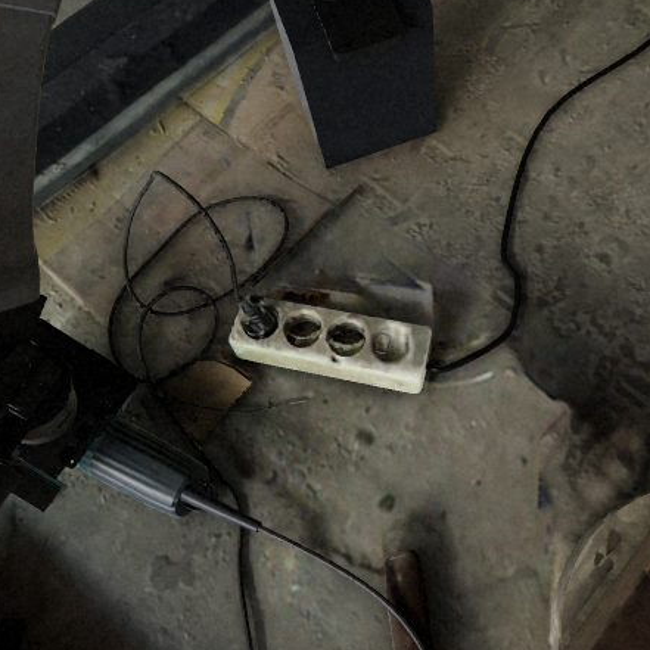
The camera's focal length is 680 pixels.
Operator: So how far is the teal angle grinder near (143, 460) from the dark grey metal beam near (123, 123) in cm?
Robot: 42.1 centimeters
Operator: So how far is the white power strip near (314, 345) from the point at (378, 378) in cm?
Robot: 7.0 centimeters
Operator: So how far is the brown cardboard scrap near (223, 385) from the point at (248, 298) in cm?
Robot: 9.2 centimeters
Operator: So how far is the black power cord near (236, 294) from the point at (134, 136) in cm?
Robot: 31.8 centimeters
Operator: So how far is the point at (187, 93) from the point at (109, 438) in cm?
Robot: 45.0 centimeters
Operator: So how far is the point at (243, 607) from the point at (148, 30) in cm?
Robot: 65.0 centimeters
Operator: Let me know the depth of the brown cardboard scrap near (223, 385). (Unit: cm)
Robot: 70.2 centimeters
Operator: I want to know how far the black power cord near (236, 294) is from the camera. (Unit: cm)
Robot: 64.6 centimeters
